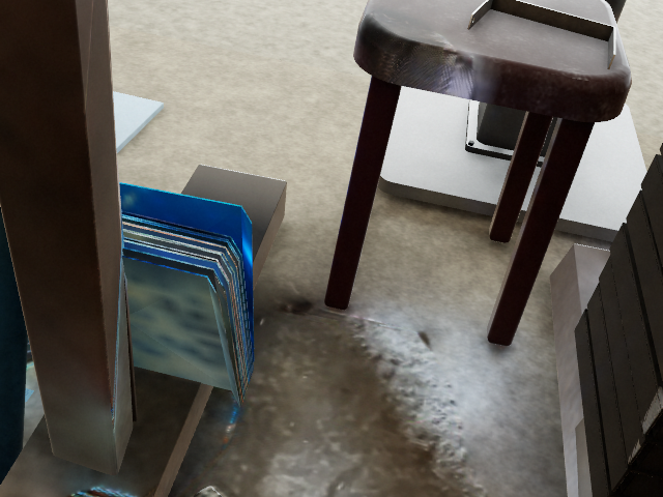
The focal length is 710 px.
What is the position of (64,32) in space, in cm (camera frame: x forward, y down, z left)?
(40.3, -12.2, 15.1)

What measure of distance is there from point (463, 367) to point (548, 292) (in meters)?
0.22

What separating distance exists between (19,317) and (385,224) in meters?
0.66

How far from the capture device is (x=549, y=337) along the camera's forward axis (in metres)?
1.01

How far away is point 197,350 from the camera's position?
712 millimetres

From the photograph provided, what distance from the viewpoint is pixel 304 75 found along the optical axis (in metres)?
1.51

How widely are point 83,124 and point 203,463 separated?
1.538ft

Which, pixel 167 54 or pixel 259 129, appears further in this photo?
pixel 167 54

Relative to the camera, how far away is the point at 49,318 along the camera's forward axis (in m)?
0.57

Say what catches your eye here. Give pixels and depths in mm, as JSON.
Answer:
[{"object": "metal strip", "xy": [535, 15], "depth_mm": 808}, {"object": "low stool", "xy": [444, 44], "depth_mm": 734}, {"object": "metal sheet", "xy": [193, 349], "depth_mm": 713}]

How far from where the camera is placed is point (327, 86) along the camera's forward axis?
4.874 feet

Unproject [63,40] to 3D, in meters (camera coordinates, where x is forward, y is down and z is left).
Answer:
(0.407, -0.119, 0.153)

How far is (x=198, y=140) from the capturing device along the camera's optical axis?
4.175ft

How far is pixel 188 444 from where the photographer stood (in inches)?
31.19

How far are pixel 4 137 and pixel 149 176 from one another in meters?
0.72

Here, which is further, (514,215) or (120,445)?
(514,215)

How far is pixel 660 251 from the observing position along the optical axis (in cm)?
68.1

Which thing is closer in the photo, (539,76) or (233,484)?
(539,76)
